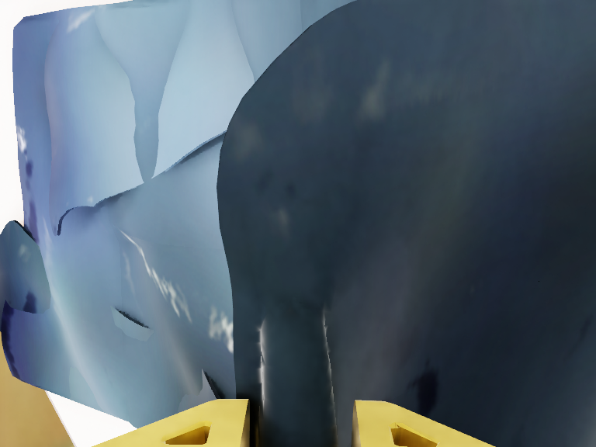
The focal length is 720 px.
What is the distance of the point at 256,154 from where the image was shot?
0.100 metres

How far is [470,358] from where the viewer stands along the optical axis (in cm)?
14.2

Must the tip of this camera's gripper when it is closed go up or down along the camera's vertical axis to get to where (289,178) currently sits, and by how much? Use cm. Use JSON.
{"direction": "up", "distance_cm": 3.2}

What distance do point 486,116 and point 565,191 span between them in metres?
0.030

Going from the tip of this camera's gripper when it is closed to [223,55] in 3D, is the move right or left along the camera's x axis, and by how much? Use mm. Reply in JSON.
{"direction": "left", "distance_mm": 28}

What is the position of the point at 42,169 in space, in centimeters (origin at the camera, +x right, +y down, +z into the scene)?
(-12.3, -2.6, 34.5)

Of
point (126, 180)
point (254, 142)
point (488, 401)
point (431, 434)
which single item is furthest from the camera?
point (126, 180)

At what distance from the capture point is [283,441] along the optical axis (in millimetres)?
81

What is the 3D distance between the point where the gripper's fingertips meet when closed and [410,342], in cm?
3.8

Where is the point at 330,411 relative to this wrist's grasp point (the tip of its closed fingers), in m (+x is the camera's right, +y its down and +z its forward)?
(0.003, -0.004, -0.011)

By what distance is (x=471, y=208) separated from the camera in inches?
5.34

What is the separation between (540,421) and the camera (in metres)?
0.149

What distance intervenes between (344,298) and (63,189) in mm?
248

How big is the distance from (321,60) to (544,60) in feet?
0.204

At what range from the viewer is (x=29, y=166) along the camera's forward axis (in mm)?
350

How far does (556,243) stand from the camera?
150 mm

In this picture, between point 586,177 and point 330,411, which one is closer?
point 330,411

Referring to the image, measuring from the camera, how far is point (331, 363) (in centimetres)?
9.4

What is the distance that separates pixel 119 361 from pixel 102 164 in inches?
3.94

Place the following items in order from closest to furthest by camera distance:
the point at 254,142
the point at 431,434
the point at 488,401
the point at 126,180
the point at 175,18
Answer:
the point at 431,434 < the point at 254,142 < the point at 488,401 < the point at 175,18 < the point at 126,180

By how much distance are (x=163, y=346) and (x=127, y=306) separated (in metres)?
0.029

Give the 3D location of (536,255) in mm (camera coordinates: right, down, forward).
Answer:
(49, 7, 148)

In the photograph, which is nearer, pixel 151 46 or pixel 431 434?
pixel 431 434

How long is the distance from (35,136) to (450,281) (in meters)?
0.263

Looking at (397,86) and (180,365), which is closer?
(397,86)

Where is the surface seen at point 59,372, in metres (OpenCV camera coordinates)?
(-0.130, 0.081, 0.391)

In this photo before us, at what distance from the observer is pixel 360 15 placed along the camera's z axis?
4.32 inches
